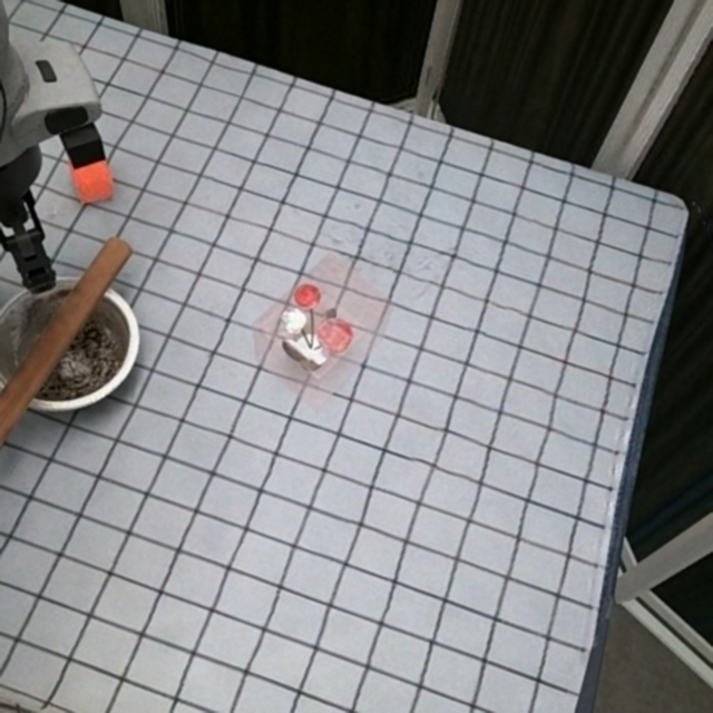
Q: What's the range from the camera to the transparent pinkish square at (329,309)?
(a) 0.405 metres (b) 0.868 metres (c) 0.189 metres (d) 1.860 metres
A: b
Q: Which sits in front relative to the camera, the spot at pixel (412,175) or the wooden stick at (25,390)?
(a) the spot at pixel (412,175) (b) the wooden stick at (25,390)
A: b
Q: How do the spot at pixel (560,220) and the spot at pixel (579,625) compare, which is closer to the camera?
(a) the spot at pixel (560,220) (b) the spot at pixel (579,625)
A: b
Q: How far does the camera sit from the bowl at (126,341)?
(a) 3.898 metres (b) 0.901 metres (c) 1.874 metres (d) 8.108 metres
A: b
